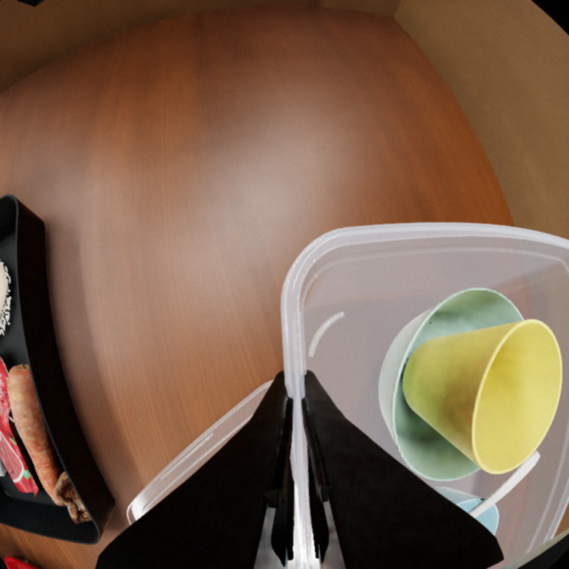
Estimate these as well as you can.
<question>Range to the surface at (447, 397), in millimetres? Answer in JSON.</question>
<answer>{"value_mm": 105}</answer>
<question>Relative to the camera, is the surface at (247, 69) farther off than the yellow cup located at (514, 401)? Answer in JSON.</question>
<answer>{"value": true}</answer>
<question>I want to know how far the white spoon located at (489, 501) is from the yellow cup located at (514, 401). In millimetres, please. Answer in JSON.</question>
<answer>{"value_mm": 73}</answer>
